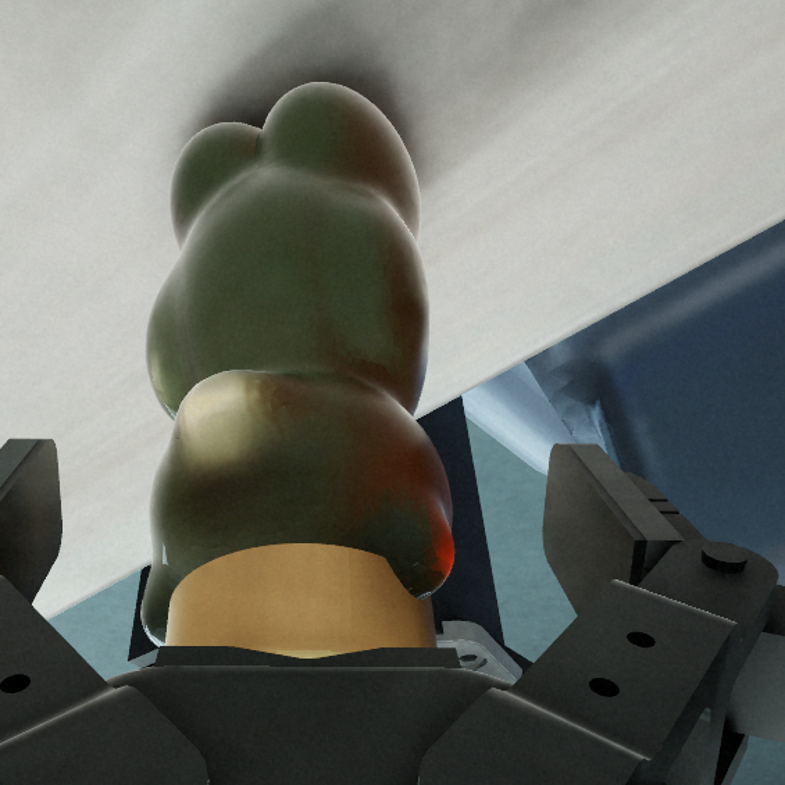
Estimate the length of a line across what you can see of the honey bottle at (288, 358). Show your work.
Actual span ≈ 5.4 cm
Endpoints: (147, 373), (429, 344)
Span in the image = √((429 - 147)² + (373 - 344)²) = 283 px
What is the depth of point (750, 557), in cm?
10.3
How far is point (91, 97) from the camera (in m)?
0.200
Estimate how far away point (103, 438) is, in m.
0.294
